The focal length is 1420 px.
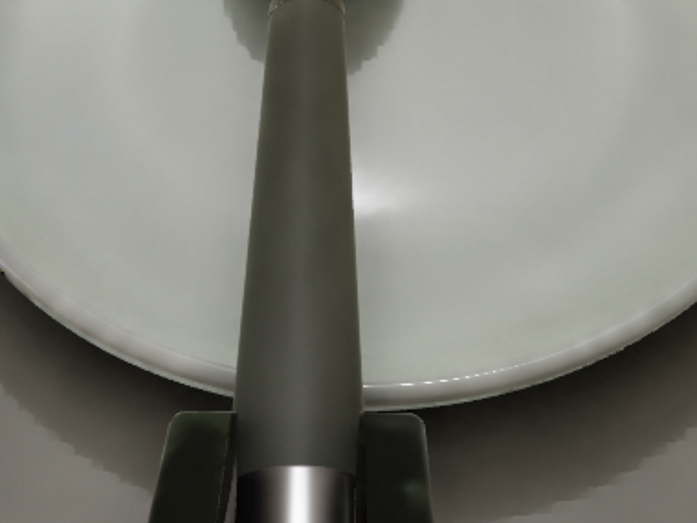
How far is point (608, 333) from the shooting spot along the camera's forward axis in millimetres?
185

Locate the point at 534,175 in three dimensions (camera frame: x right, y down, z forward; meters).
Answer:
(0.028, -0.013, 0.214)

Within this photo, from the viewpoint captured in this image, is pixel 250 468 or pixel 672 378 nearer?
pixel 250 468

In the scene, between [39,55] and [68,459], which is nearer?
[68,459]

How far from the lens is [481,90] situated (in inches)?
8.80

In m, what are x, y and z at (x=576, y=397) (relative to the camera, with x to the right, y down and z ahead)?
(0.032, 0.019, 0.199)

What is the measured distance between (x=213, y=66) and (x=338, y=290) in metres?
0.076

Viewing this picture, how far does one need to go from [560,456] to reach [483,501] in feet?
0.042

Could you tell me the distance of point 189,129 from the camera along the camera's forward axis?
0.220 meters

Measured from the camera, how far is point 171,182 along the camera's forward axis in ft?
0.701

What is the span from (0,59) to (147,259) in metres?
0.046

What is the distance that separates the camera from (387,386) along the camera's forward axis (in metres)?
0.181

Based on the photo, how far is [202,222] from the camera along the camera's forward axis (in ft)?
0.686

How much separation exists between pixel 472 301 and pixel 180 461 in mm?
69

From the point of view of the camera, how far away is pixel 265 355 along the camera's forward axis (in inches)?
6.13

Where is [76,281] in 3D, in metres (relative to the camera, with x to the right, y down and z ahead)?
(-0.038, 0.003, 0.196)

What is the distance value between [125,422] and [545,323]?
0.060 meters

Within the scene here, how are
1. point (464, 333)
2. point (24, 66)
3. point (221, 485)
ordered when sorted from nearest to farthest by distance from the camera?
point (221, 485) → point (464, 333) → point (24, 66)

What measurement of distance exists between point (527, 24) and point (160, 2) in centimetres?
6.1

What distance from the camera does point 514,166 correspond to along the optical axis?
215mm

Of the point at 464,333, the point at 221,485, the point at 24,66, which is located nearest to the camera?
the point at 221,485

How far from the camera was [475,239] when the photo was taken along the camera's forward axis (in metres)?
0.207

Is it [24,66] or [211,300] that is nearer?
[211,300]
